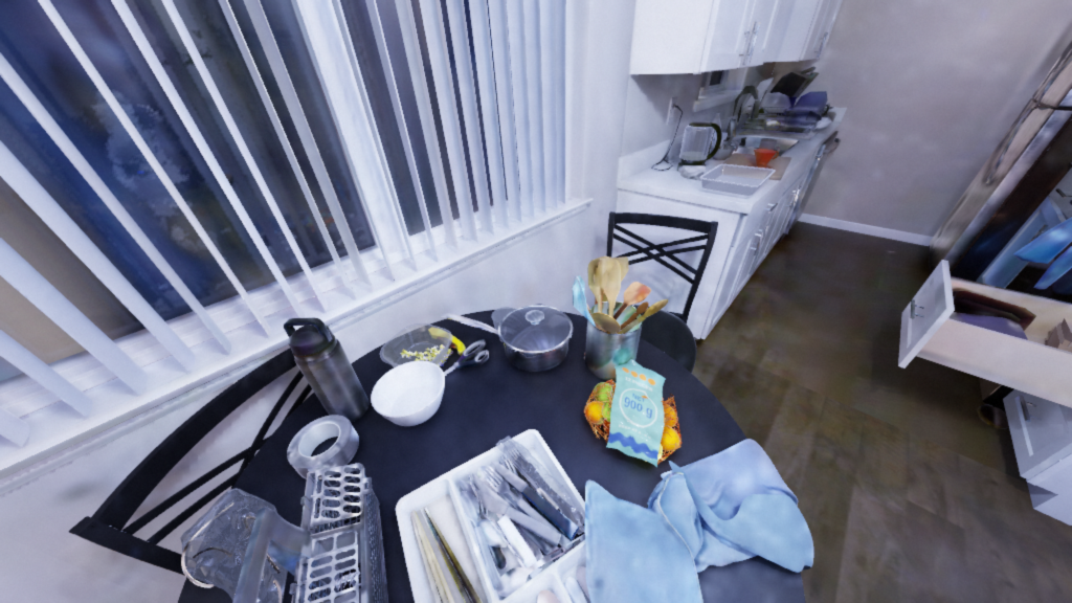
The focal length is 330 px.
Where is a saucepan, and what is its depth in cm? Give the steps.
Position in the image: (532, 365)
Opposite edges: (505, 355), (565, 356)
Size in the image = √((565 - 505)² + (356 - 355)²) = 60 px
True size ≈ 16.0 cm
Distance = focal length · true size / size in the image = 330 · 16.0 / 60 = 88.0 cm
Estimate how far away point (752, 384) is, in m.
1.73
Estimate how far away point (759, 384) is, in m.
1.73
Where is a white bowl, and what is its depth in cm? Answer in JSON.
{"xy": [421, 387], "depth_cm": 84.6}
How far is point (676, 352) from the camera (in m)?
1.30
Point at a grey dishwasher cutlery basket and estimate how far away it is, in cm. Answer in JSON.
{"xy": [341, 549], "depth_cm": 46.3}
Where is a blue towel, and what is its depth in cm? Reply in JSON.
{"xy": [706, 499], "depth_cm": 60.9}
